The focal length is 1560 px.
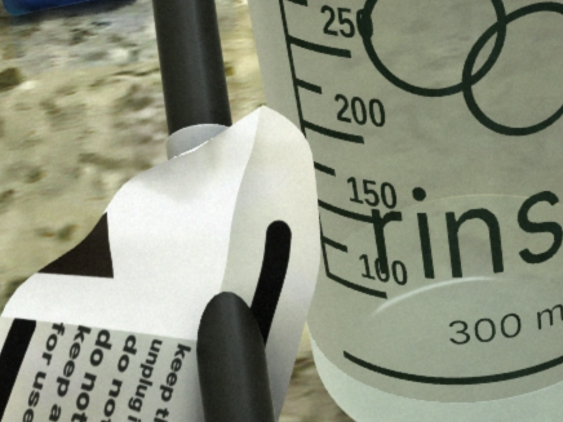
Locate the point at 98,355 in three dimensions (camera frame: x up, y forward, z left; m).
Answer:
(-0.017, 0.180, 0.021)

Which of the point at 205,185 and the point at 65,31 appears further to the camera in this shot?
the point at 65,31

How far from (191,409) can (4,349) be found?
0.023m

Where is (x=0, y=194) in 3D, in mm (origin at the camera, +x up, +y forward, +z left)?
(4, 349, 63)

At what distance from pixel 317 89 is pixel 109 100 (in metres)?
0.162

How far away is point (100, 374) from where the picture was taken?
18.0 centimetres

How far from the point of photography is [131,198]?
0.181 meters

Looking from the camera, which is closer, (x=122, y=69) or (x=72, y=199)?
(x=72, y=199)

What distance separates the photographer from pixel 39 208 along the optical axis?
342 mm

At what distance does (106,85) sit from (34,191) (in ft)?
0.149

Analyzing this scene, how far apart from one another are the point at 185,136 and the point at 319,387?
10.0 centimetres

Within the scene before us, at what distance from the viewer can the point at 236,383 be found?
6.94 inches

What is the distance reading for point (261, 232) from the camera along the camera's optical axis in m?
0.183

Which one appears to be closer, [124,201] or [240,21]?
[124,201]

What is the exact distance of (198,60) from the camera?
19.5 cm

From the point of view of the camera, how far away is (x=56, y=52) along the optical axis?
40.2 cm

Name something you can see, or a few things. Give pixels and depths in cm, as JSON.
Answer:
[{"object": "black power cord", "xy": [181, 60], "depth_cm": 19.5}]

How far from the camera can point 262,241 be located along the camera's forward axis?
0.183m
